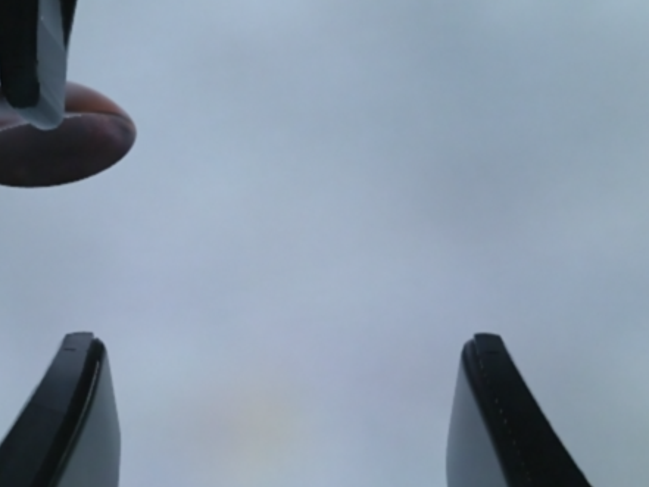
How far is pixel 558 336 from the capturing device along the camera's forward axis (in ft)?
2.324

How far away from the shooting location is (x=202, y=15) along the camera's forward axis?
2.813ft

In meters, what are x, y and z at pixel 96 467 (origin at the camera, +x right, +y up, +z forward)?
(-0.027, -0.026, 0.121)

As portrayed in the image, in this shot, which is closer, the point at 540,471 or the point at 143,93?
the point at 540,471

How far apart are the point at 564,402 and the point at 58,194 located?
1.323 ft

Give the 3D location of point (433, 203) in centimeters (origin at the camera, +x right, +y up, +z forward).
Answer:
(8.0, 2.9, 76.2)

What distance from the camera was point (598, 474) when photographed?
0.665 metres

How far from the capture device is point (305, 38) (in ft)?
2.752

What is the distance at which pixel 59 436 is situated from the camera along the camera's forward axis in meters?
0.111

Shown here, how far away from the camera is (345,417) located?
0.694 meters

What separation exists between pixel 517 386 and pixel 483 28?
29.23 inches

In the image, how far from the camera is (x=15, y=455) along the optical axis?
109 mm

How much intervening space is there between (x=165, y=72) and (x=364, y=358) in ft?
0.964

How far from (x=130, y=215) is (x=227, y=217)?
0.244ft

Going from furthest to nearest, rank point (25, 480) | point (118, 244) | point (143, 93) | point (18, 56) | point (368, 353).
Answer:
point (143, 93)
point (118, 244)
point (368, 353)
point (18, 56)
point (25, 480)

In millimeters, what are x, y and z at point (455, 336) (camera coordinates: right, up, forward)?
(90, -64, 714)

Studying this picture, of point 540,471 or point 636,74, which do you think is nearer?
point 540,471

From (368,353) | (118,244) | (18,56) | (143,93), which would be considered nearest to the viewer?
(18,56)

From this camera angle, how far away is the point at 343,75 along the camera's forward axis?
819 mm

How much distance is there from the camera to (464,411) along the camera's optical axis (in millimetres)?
125

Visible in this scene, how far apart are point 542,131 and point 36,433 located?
27.84 inches

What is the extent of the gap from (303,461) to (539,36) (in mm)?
386

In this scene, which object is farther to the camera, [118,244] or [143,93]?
[143,93]
